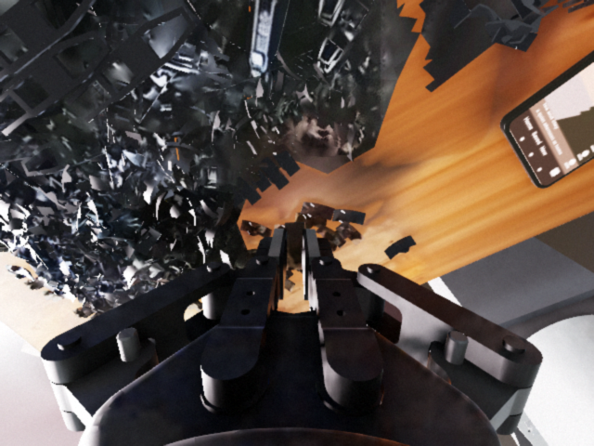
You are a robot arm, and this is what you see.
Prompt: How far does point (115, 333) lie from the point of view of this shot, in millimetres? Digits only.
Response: 78

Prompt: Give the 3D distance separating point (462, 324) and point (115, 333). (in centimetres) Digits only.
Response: 9.6

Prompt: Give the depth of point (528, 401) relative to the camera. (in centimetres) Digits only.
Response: 30.5

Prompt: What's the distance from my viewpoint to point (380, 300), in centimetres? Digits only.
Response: 11.1

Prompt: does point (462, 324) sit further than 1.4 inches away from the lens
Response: Yes.

